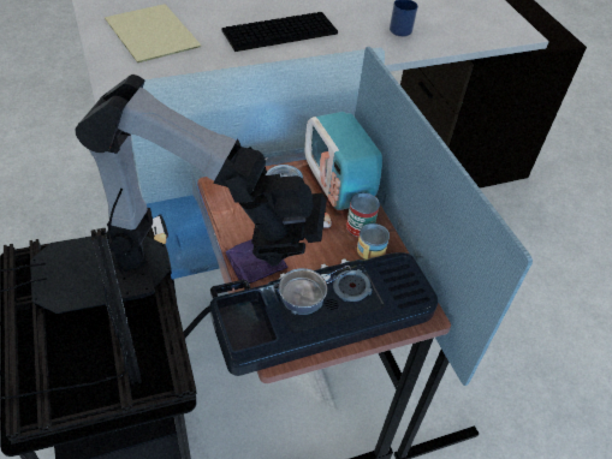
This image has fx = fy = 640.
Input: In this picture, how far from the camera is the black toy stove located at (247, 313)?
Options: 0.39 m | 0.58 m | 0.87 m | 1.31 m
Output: 1.31 m
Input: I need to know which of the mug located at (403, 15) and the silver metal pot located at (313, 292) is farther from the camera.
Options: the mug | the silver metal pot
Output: the mug
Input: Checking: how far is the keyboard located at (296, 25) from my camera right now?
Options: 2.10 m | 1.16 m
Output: 2.10 m
